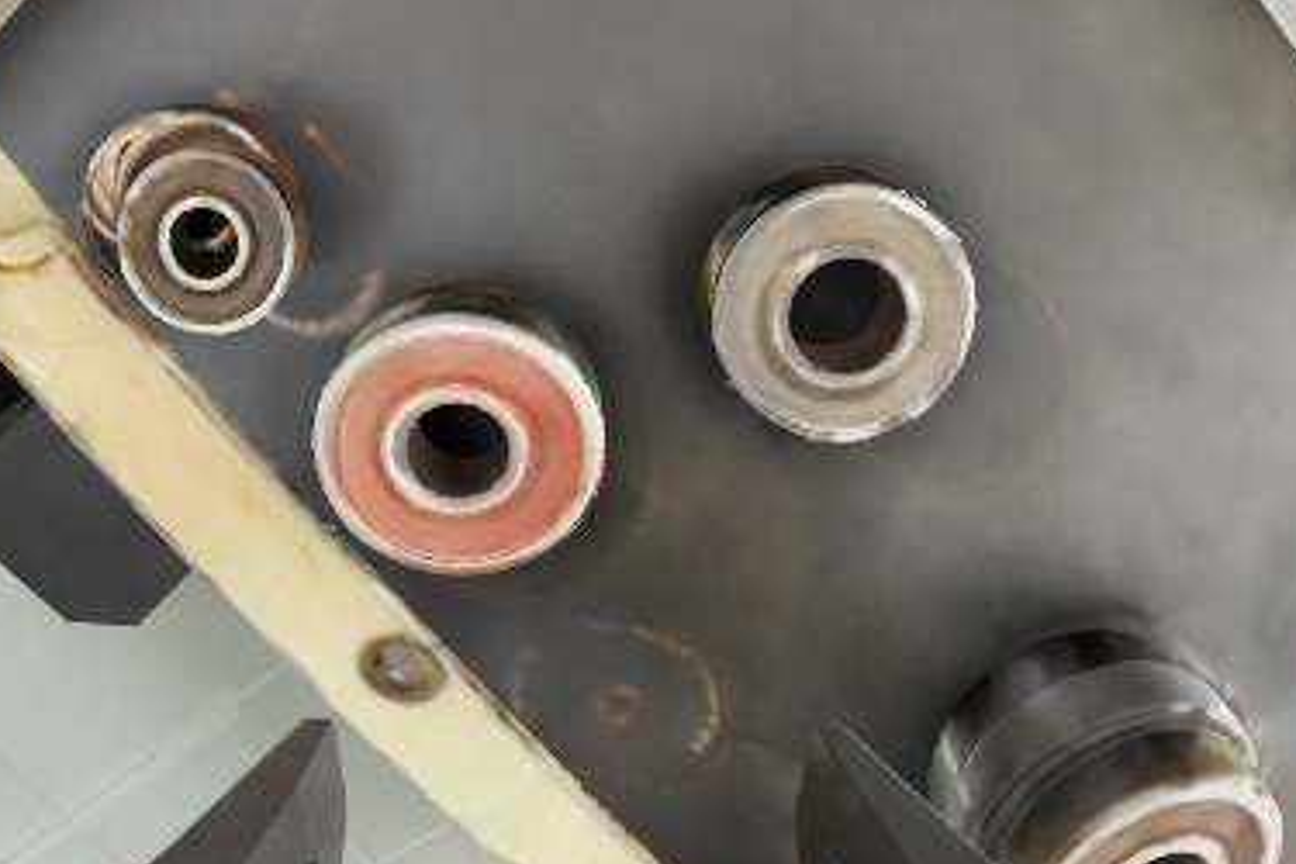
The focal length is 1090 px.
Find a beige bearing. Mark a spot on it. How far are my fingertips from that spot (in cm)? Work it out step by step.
Where the fingertips would meet: at (573, 768), depth ≈ 11.2 cm
Beige bearing: at (786, 219), depth ≈ 12.5 cm
Ahead = object depth - fingertip depth = 12.5 - 11.2 = 1.3 cm
Right of the fingertips ≈ 2.5 cm
Down from the fingertips ≈ -6.2 cm
Total distance = √(ahead² + right² + down²) = √(1.3² + 2.5² + (-6.2)²) = 6.8 cm
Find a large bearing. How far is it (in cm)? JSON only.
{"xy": [983, 786], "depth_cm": 15.3}
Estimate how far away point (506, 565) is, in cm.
14.3
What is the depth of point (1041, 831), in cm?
14.2
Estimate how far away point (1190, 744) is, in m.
0.139
